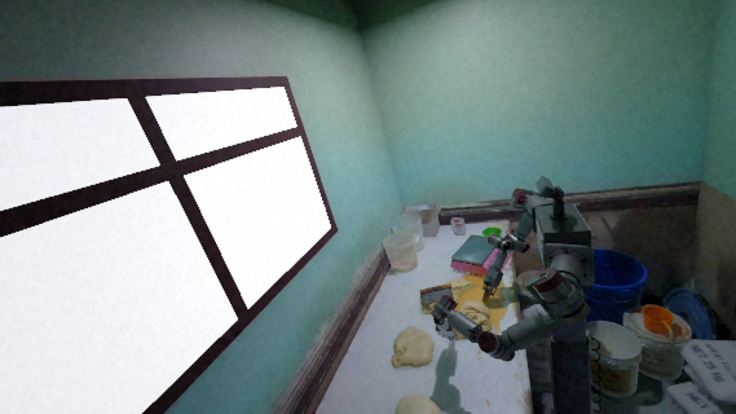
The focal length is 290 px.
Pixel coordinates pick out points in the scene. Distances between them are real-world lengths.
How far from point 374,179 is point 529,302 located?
1.666m

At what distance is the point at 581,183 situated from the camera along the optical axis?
216.5cm

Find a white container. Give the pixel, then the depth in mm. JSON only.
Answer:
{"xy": [414, 225], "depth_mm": 2355}

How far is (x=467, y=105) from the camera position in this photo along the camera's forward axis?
2.256m

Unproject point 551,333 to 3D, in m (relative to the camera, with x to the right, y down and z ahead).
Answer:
(0.622, 0.423, 0.961)

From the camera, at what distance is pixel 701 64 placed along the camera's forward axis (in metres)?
1.651

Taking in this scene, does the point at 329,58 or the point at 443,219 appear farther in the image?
the point at 443,219

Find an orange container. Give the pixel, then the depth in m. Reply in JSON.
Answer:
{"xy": [652, 321], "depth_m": 1.737}

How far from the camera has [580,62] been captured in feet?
6.142

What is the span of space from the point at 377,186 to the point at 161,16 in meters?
1.656

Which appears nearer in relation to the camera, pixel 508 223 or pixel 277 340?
pixel 277 340

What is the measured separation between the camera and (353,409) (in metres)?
1.339

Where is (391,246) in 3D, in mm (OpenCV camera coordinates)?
(182, 293, 2161)

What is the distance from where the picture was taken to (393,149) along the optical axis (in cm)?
265.8

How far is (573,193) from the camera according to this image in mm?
2214

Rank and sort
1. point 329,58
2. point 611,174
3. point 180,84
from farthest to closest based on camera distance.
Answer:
point 611,174 > point 329,58 > point 180,84

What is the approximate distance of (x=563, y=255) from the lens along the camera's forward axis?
108.1cm

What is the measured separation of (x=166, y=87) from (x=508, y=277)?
200.1cm

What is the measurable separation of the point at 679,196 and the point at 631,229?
1.188 feet
